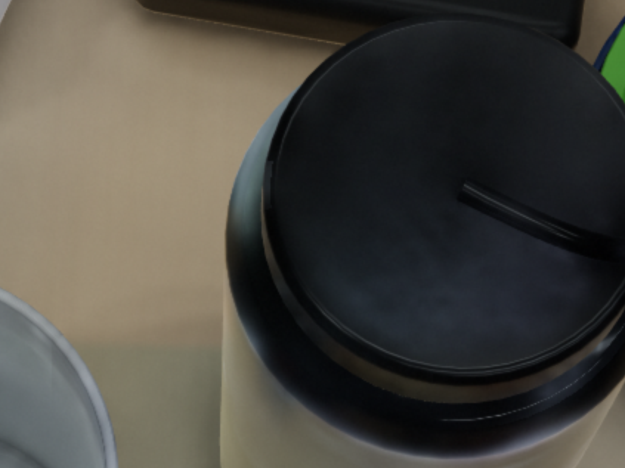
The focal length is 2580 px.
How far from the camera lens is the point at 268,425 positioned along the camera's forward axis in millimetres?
551

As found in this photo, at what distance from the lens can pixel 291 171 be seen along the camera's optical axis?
493 millimetres

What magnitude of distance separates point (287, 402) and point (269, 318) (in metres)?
0.02

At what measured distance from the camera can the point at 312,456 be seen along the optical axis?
0.54 m

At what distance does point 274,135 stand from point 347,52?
0.073 feet

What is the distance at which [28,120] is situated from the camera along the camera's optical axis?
0.72 metres

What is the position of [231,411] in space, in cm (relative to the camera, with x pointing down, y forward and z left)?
(4.1, 59.6, 1.9)

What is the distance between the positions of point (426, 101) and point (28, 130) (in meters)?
0.24

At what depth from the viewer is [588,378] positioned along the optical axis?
0.51 m

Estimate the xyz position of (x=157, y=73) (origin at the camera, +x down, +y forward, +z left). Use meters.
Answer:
(-0.045, 0.723, 0.044)

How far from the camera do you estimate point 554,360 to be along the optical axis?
1.587 ft

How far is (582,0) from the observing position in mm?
707

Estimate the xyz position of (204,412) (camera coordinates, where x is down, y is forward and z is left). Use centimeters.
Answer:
(4.8, 69.3, 2.9)

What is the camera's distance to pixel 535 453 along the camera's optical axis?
0.52m

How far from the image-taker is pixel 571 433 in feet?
1.71
